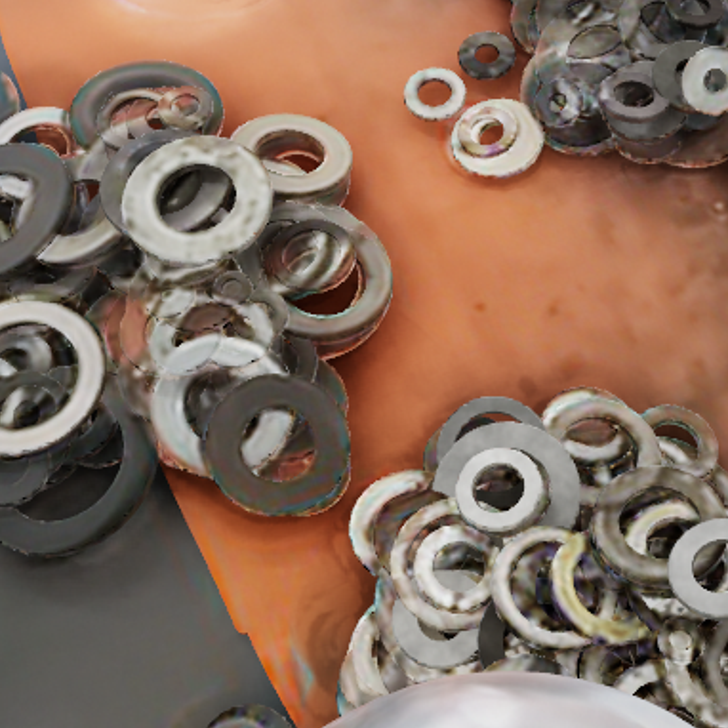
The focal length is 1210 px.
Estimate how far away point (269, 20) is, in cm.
24.1
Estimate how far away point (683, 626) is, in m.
0.17
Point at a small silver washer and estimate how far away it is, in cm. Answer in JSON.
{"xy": [435, 73], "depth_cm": 23.0}
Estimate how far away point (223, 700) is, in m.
0.19
